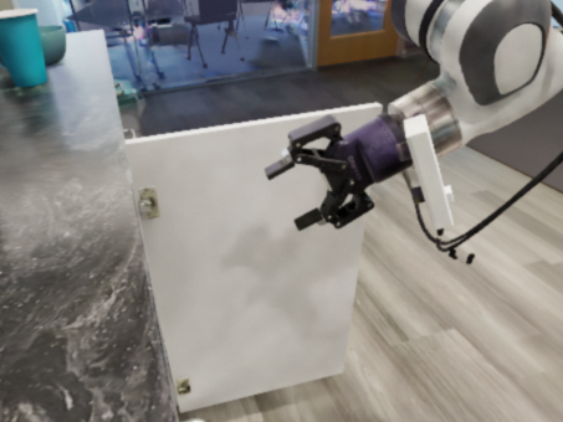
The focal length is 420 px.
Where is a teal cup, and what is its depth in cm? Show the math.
Location: (20, 31)
Edges: (7, 10), (19, 86)
Apparent span = sqrt((19 - 7)^2 + (86 - 10)^2) = 77 px
Actual span ≈ 13.8 cm
Distance = focal length * actual span / apparent span = 420 * 13.8 / 77 = 75.3 cm
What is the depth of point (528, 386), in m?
1.157
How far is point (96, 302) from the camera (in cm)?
27.8
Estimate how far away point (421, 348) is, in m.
1.290
